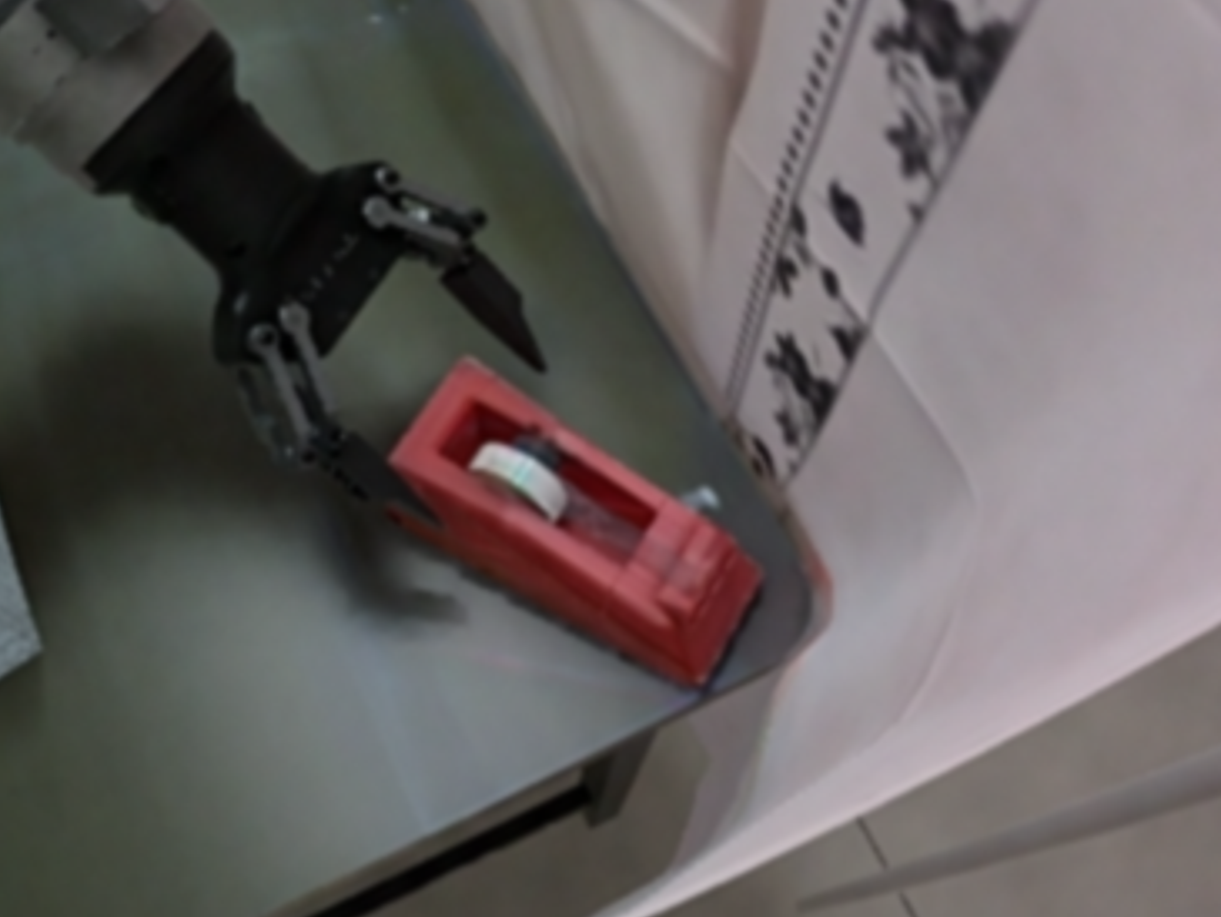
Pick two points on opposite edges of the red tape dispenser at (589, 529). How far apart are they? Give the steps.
True span ~ 16.2 cm
Edge pixels: (411, 427), (740, 615)
Apparent span = sqrt((740 - 411)**2 + (615 - 427)**2) = 379 px
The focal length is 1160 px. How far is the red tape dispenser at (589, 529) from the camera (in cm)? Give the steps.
Depth = focal length * true span / apparent span = 1160 * 16.2 / 379 = 49.6 cm
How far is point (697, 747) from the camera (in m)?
1.254
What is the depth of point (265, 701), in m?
0.476
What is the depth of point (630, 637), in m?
0.485
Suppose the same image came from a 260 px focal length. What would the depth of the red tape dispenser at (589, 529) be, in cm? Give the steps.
Depth = focal length * true span / apparent span = 260 * 16.2 / 379 = 11.1 cm
